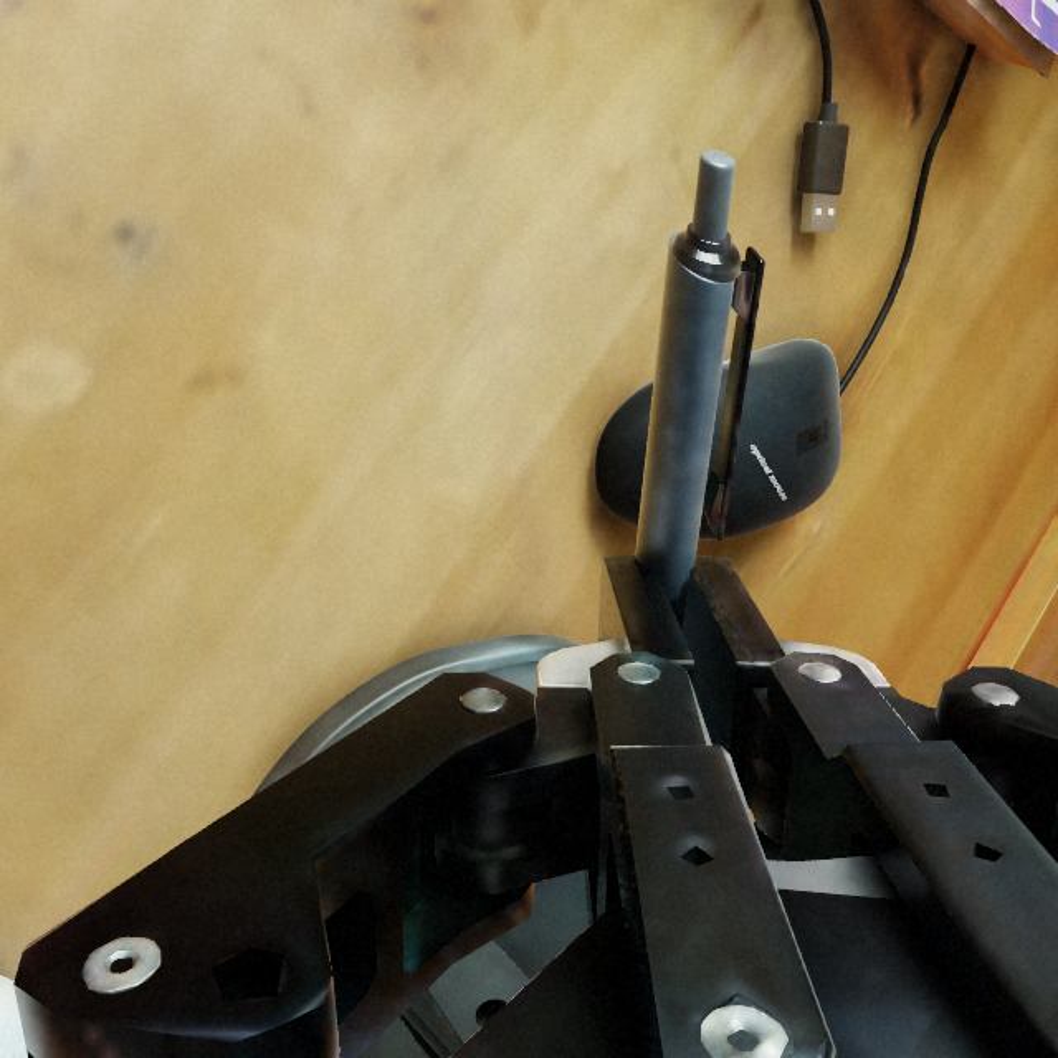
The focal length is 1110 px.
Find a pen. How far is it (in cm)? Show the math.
Location: (676, 399)
Edges: (653, 385), (743, 395)
Size in the image = sqrt((743 - 653)**2 + (395 - 385)**2) = 91 px
Real size ~ 1.3 cm
Distance from the camera = focal length * real size / size in the image = 1110 * 1.3 / 91 = 15.9 cm
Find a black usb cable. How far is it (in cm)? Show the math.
Location: (825, 190)
Edges: (818, 232), (830, 46)
Size in the image = sqrt((830 - 818)**2 + (232 - 46)**2) = 186 px
Real size ~ 5.6 cm
Distance from the camera = focal length * real size / size in the image = 1110 * 5.6 / 186 = 33.4 cm
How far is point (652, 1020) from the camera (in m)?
0.074
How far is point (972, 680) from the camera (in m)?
0.127
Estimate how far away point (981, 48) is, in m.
0.390
